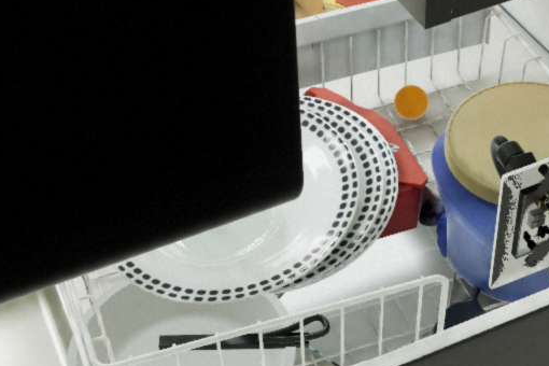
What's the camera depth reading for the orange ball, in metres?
1.25 m.

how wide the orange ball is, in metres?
0.04 m.

